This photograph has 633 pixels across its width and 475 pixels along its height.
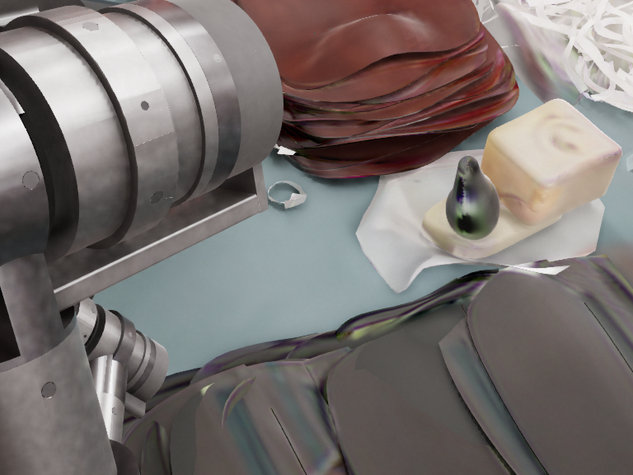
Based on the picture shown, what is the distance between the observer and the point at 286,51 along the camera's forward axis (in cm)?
108.9

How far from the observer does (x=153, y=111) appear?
1.199 feet

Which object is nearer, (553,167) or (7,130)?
(7,130)

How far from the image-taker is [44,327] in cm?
36.2

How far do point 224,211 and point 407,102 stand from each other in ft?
2.239

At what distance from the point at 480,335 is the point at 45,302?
0.642 meters

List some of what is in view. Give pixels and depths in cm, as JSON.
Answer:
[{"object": "grey panel", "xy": [297, 412], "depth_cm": 86.2}, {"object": "cream block", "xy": [538, 157], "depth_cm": 99.8}]

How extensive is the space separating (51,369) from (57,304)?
0.027 meters

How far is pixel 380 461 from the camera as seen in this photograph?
0.835 meters

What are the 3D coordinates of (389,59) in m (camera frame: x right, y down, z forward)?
(0.090, -0.220, 1.105)

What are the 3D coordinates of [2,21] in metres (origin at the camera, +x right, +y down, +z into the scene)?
(-0.138, -0.095, 0.394)

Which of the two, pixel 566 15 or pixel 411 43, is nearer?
pixel 411 43

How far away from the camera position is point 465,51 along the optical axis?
114.3 centimetres

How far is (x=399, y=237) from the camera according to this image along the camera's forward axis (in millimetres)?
1050

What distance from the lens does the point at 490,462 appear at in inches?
33.49

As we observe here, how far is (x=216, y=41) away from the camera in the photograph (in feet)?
1.327

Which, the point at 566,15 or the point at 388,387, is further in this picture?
the point at 566,15

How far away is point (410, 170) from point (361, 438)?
1.282 ft
